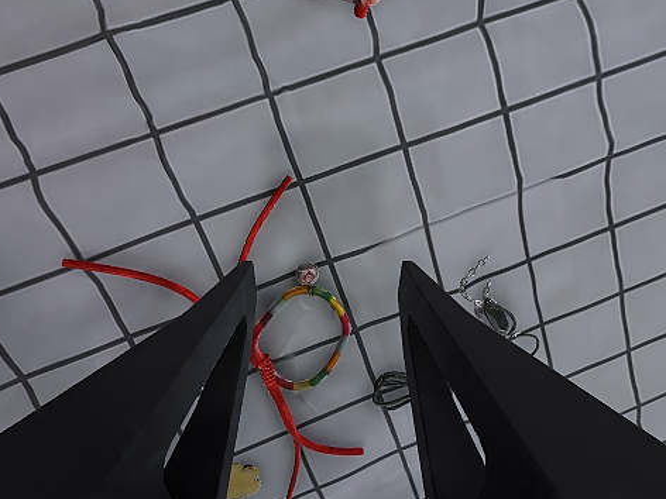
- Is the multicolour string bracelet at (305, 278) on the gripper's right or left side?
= left
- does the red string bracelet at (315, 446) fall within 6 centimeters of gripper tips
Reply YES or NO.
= NO.
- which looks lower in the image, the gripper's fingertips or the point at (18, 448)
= The point at (18, 448).
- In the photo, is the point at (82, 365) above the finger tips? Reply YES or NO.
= NO.
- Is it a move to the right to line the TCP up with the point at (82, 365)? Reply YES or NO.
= NO.
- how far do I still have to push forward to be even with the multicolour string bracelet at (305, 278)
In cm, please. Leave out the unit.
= 4.5
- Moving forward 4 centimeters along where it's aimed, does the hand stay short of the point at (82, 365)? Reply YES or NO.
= NO.
